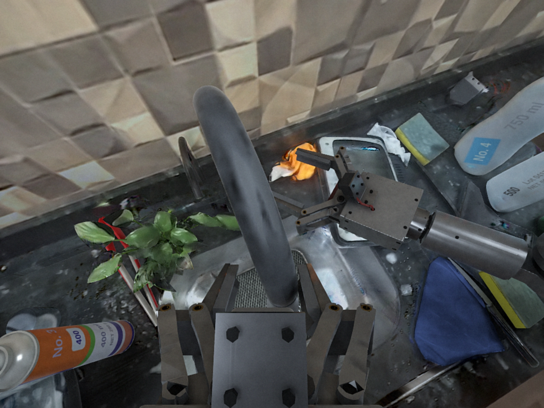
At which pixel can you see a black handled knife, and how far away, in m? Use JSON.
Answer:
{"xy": [526, 354], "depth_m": 0.416}

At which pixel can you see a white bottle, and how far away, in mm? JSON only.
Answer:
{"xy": [479, 154], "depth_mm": 523}

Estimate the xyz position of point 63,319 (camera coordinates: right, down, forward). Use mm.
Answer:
(-406, 225, 466)

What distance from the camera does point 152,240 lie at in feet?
1.230

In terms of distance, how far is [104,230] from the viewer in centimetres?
34.7

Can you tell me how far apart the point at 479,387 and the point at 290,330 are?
559 mm

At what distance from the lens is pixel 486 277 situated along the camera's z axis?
0.455 metres

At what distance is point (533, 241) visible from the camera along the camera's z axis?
48.9 centimetres

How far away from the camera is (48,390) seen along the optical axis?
1.234 ft

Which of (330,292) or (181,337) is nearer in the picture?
(181,337)

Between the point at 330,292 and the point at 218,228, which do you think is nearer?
the point at 218,228

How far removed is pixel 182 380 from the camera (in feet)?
0.301

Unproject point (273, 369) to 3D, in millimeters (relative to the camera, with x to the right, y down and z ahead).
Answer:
(1, 48, 69)

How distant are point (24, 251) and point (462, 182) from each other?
3.194ft

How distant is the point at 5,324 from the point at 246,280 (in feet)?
1.610

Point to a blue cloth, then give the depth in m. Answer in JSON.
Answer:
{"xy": [444, 315], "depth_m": 0.449}

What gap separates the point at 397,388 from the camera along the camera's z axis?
1.393 feet

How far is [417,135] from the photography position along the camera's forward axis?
58.7cm

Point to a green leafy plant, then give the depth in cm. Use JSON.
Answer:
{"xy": [162, 246], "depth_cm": 39.9}

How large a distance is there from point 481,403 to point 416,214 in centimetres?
37.6
